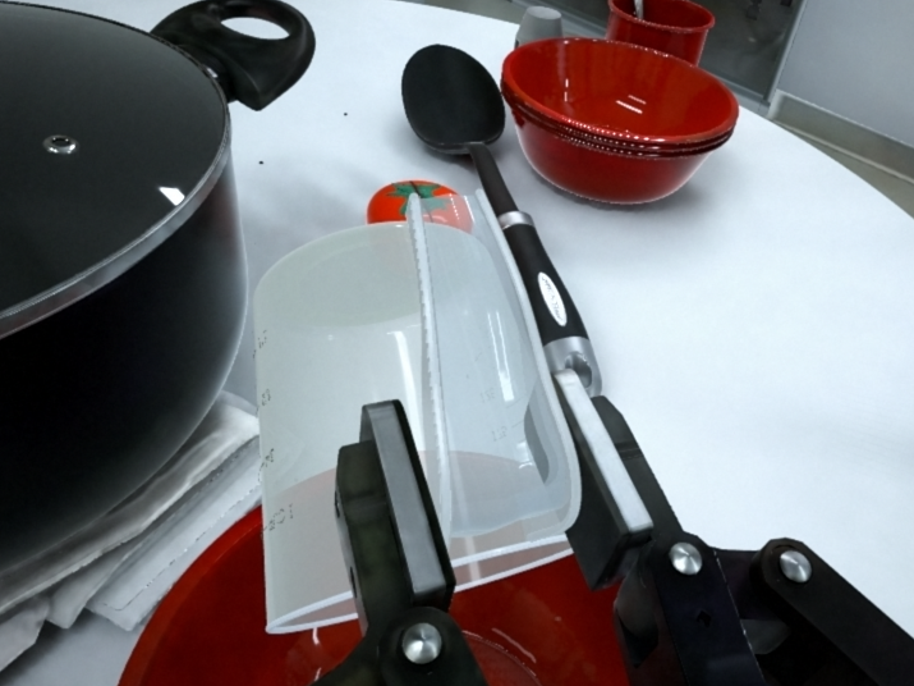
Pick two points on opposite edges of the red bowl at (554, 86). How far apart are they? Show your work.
Physical size ≈ 15.9 cm
Opposite edges: (503, 62), (736, 120)
Size in the image = √((736 − 503)² + (120 − 62)²) = 240 px
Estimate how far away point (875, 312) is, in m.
0.47
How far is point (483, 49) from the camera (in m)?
0.70
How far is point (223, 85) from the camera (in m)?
0.34
